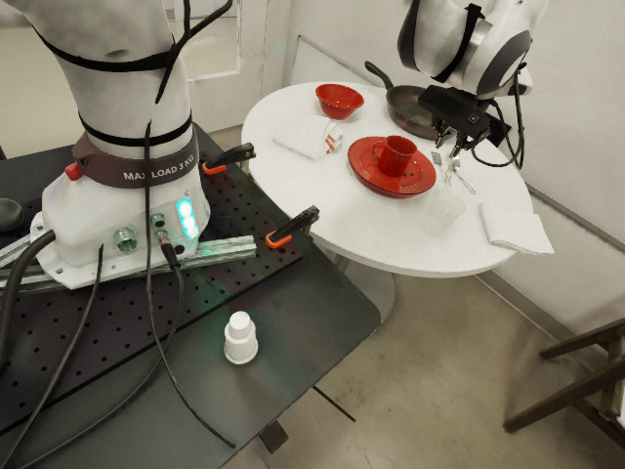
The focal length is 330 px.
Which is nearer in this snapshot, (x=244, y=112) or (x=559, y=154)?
(x=559, y=154)

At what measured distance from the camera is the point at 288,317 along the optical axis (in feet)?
1.508

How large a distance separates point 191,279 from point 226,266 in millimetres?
51

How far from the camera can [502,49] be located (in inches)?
17.48

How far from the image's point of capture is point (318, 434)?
1124mm

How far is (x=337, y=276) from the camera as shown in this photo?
0.522m

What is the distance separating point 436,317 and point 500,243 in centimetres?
79.9

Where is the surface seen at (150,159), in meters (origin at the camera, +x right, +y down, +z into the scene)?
(-0.175, -0.081, 0.353)

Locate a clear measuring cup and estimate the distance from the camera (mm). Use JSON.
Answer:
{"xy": [445, 200], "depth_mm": 807}

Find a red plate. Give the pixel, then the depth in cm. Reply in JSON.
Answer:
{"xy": [425, 170], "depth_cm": 93.8}

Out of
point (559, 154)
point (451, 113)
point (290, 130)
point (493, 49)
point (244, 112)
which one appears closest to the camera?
point (493, 49)

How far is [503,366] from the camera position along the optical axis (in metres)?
1.429

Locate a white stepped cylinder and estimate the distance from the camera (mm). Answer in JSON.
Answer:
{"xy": [244, 338], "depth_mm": 374}

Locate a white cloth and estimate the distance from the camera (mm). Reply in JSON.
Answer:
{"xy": [529, 239], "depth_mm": 839}

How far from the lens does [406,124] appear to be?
1.091 meters

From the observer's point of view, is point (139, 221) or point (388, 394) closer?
point (139, 221)

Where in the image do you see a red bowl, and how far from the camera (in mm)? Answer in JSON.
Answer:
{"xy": [342, 108], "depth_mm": 1033}

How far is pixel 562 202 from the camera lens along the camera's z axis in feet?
4.309

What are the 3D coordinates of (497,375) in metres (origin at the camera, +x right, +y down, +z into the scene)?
(0.795, 0.606, 1.396)

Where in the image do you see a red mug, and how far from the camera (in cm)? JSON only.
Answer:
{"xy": [395, 146], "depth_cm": 92.0}

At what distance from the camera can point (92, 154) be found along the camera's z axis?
1.135ft

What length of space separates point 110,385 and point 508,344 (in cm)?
164.8

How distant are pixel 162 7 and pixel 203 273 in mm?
317
